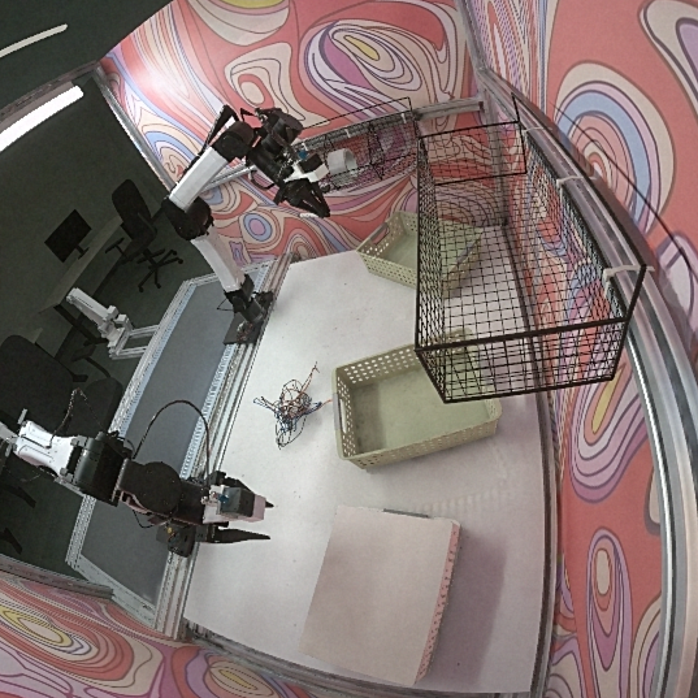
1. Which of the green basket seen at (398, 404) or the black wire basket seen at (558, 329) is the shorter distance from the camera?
The black wire basket, by the look of it.
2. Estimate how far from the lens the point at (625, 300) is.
It's about 18.3 centimetres away.
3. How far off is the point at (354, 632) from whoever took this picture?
It's 40.9 centimetres away.
